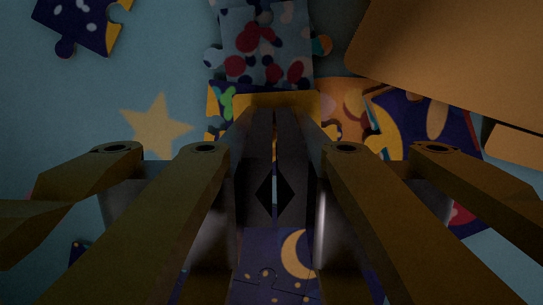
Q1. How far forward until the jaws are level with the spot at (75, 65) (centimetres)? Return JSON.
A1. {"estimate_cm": 2.5}

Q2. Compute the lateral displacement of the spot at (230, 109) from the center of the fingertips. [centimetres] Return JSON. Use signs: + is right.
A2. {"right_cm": -2.2}

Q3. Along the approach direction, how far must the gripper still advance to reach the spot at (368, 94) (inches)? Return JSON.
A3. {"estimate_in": 0.4}

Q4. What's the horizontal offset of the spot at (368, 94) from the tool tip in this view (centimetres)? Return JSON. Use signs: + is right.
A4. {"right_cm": 4.7}

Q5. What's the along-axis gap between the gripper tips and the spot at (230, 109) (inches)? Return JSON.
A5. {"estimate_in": 0.4}

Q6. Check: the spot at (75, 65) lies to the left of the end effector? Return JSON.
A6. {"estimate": true}

